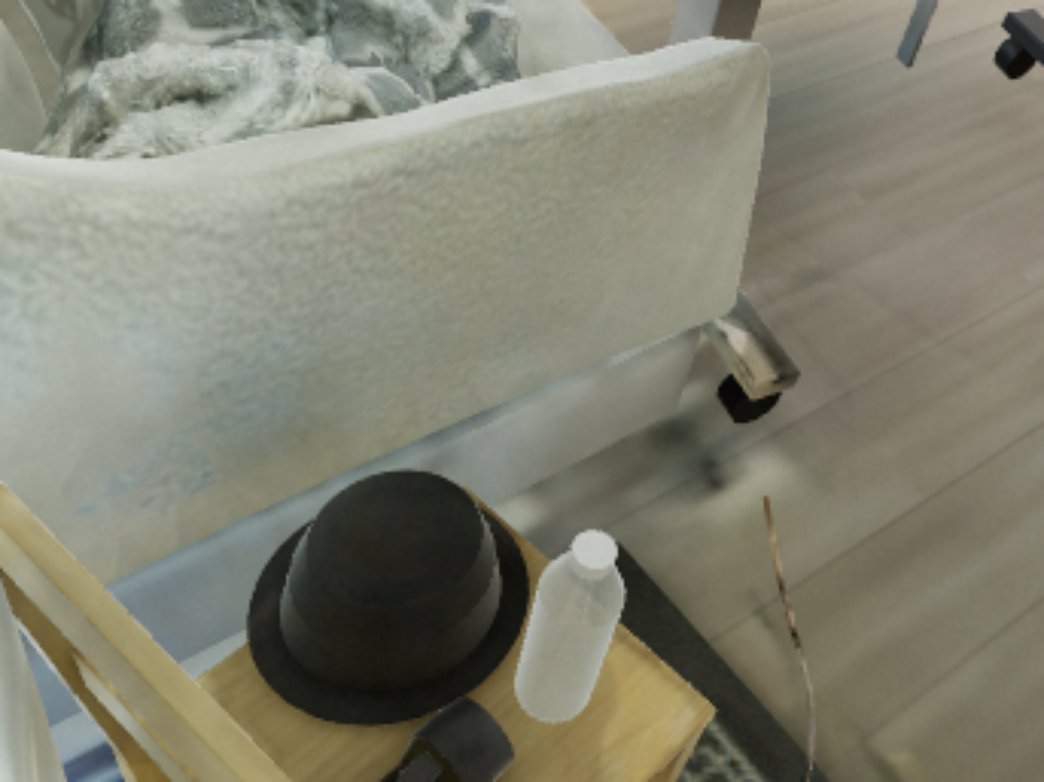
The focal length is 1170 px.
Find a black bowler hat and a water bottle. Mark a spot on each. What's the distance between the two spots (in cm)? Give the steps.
Black bowler hat: pixel (391, 649), depth ≈ 84.2 cm
Water bottle: pixel (570, 637), depth ≈ 78.7 cm
Gap across the image ≈ 13.6 cm
Depth gap = 84.2 - 78.7 = 5.5 cm
Distance = √(gap across the image² + depth gap²) = √(13.6² + 5.5²) = 14.7 cm
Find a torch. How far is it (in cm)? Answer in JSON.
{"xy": [473, 740], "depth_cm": 80.5}
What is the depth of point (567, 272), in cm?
108.8
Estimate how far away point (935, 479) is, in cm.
157.7
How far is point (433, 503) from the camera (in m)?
0.878
